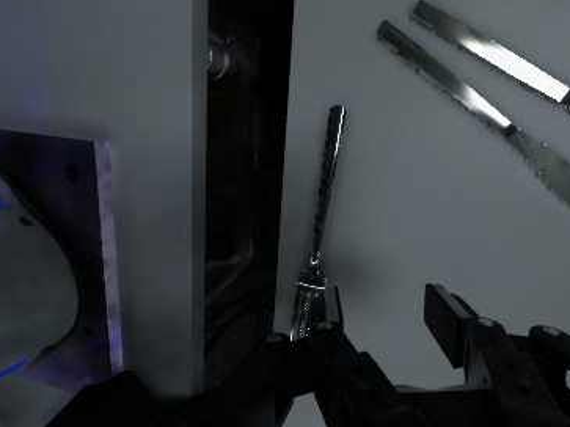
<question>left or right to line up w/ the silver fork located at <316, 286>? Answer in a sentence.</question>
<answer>With respect to the fingers, the silver fork located at <316, 286> is located on the left.</answer>
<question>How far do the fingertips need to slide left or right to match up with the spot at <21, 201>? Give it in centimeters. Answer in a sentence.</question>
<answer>The left-right offset of the spot at <21, 201> with respect to the end effector is 27.6 centimeters to the left.</answer>
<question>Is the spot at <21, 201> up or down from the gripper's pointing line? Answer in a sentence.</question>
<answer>In the gripper's frame, the vertical direction toward the spot at <21, 201> is up.</answer>
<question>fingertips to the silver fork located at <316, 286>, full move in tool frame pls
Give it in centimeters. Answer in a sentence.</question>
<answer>The TCP reaches the silver fork located at <316, 286> after a tool-frame translation of 3.3 centimeters to the left, 3.7 centimeters down and 10.9 centimeters forward.</answer>
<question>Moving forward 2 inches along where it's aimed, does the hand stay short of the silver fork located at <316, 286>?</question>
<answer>yes</answer>
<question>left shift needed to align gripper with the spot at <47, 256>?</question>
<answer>yes</answer>
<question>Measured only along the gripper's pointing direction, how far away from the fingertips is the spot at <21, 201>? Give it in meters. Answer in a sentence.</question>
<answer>Counting only the direction the gripper points, the spot at <21, 201> is ahead of the jaw tips by 0.102 meters.</answer>
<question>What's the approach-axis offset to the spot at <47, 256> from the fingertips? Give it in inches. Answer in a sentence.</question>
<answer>Projected onto the approach axis, the distance from the fingertips to the spot at <47, 256> comes to 3.5 inches.</answer>
